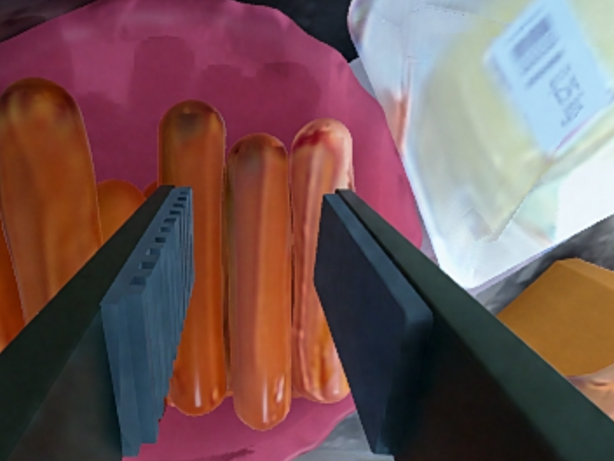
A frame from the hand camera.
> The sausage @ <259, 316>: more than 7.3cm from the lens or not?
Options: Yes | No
Yes
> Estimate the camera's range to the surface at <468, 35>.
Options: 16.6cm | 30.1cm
16.6cm
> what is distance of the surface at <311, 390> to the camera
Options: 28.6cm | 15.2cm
15.2cm
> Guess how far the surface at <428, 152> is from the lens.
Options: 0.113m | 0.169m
0.169m
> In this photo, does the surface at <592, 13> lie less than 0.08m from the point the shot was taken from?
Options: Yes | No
No
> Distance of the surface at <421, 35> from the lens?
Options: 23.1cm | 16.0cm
16.0cm
